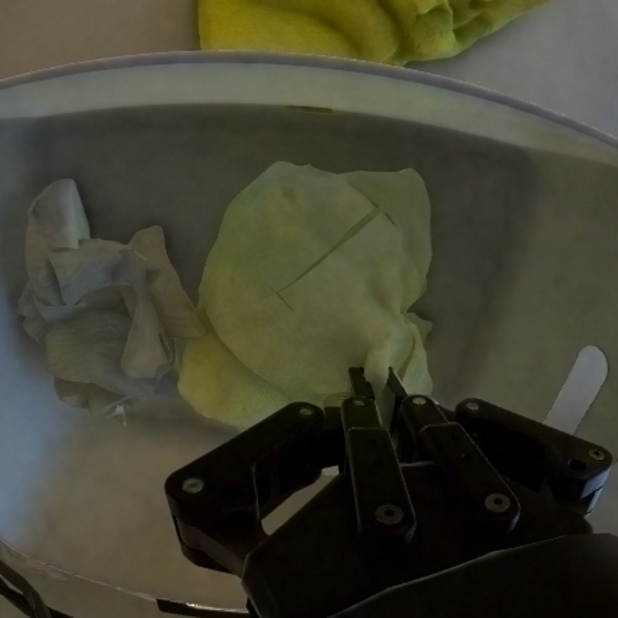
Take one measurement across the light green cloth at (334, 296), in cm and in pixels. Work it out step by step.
Physical span ~ 11.4 cm
Edge pixels: (198, 296), (420, 296)
Span in pixels = 420 - 198 = 222 px
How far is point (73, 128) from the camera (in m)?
0.203
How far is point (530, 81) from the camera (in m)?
0.193
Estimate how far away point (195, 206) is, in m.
0.233
